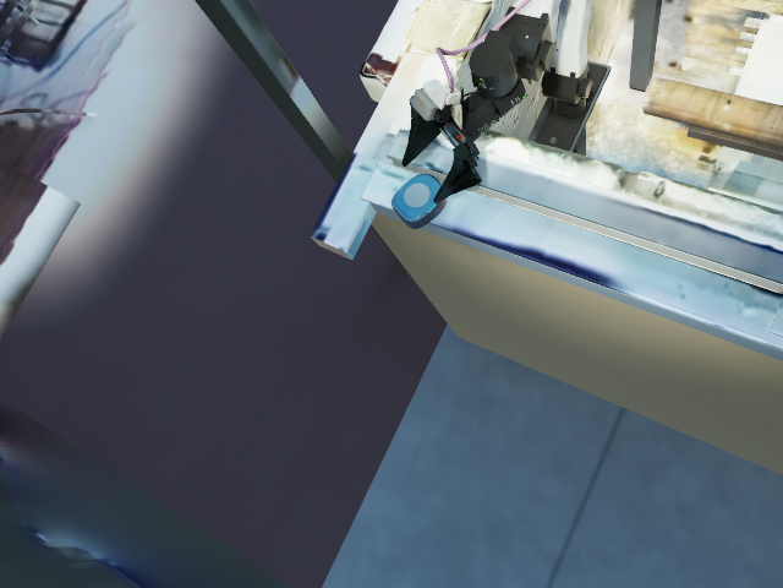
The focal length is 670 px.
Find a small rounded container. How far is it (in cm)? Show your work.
Location: (414, 212)
Edges: (406, 182), (434, 217)
Size in pixels = √((434 − 406)² + (217 − 182)²) = 45 px
Real size ≈ 7.4 cm
Depth = focal length × real size ÷ size in pixels = 670 × 7.4 ÷ 45 = 110.2 cm
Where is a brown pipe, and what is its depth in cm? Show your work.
Location: (731, 121)
Edges: (711, 130), (721, 91)
Size in pixels = √((721 − 711)² + (130 − 91)²) = 40 px
Real size ≈ 7.6 cm
Depth = focal length × real size ÷ size in pixels = 670 × 7.6 ÷ 40 = 127.3 cm
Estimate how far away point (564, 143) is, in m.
1.36
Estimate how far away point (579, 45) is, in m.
1.20
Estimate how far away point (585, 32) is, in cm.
119.6
